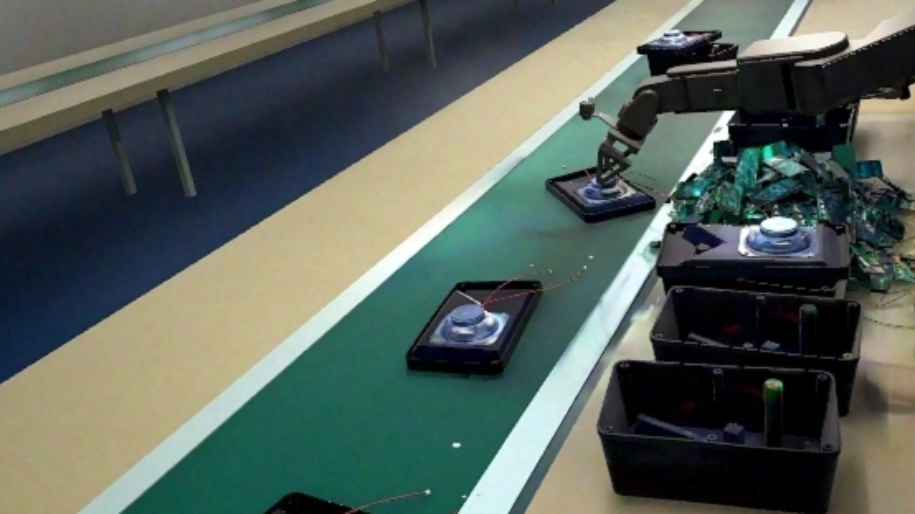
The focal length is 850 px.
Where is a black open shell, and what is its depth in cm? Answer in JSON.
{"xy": [765, 435], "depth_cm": 92.6}
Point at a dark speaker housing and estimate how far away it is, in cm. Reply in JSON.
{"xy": [620, 190], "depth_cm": 163.4}
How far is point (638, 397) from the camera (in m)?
0.991
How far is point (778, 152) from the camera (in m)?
1.389
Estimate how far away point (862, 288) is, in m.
1.237
